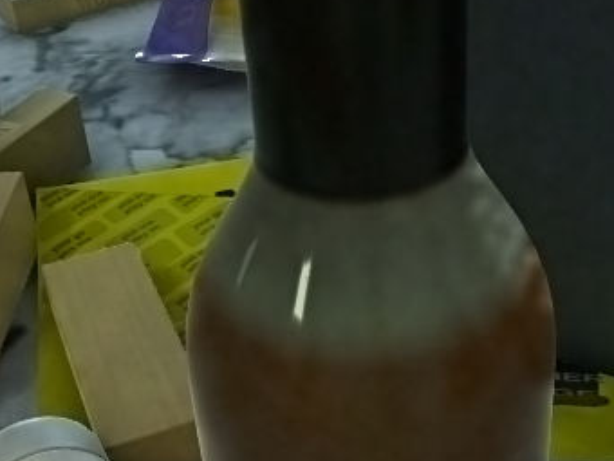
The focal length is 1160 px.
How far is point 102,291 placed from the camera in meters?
0.294

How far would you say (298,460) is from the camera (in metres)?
0.133

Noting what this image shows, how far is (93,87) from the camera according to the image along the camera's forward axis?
42.6 cm

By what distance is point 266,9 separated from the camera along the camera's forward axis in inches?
4.59

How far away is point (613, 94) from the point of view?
239 millimetres

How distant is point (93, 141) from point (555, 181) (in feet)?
0.612

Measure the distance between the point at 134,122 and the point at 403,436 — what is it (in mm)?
289

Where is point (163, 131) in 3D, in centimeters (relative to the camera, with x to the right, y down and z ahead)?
(-4.8, -3.4, 39.6)

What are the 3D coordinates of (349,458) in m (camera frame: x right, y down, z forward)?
(0.005, 0.026, 0.131)

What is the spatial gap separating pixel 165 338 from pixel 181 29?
165mm

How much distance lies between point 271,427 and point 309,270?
0.063 ft

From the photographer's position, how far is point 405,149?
12.2 cm

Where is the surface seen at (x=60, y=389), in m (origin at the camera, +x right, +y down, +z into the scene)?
(-0.061, 0.039, 0.288)

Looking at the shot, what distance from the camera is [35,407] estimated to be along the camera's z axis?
0.938ft

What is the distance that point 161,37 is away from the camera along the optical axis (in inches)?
16.19

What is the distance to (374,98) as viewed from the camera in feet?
0.387
